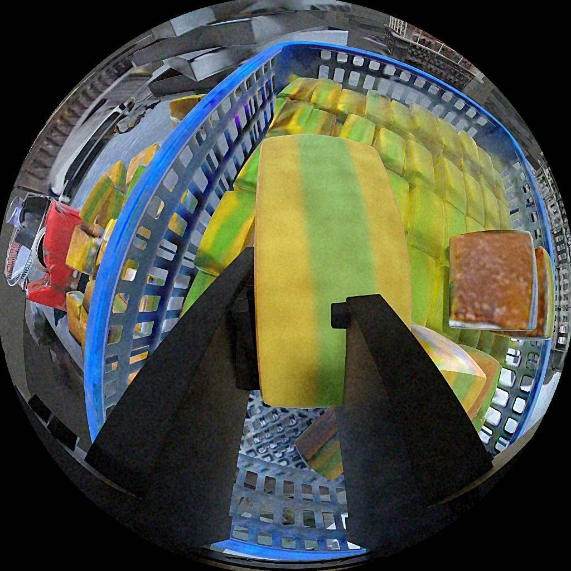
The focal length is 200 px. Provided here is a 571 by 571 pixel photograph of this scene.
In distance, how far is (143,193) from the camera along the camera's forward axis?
10.0 centimetres

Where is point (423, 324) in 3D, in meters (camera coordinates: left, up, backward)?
(-0.111, -0.031, -0.132)

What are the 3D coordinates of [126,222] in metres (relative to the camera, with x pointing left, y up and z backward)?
(0.103, 0.041, -0.096)

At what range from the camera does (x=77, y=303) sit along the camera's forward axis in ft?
0.63

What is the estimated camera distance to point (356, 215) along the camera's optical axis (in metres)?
0.04

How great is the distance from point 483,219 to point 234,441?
0.961ft

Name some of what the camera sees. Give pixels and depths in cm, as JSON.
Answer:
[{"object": "blue plastic basket", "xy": [187, 133], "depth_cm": 11.0}, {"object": "wrapped cake block", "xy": [353, 207], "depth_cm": 3.9}]

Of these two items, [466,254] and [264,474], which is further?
[264,474]

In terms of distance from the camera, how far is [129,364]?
0.12 m

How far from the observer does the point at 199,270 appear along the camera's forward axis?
0.508ft

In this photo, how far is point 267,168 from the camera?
0.135ft

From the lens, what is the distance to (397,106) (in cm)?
16.2

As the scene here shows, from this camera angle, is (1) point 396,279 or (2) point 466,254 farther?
(2) point 466,254

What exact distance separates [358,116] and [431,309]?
0.736 feet

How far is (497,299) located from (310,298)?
6.16 inches

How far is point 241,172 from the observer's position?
0.514 feet

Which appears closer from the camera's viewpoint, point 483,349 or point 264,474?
point 483,349

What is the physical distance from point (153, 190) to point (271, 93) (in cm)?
23.7
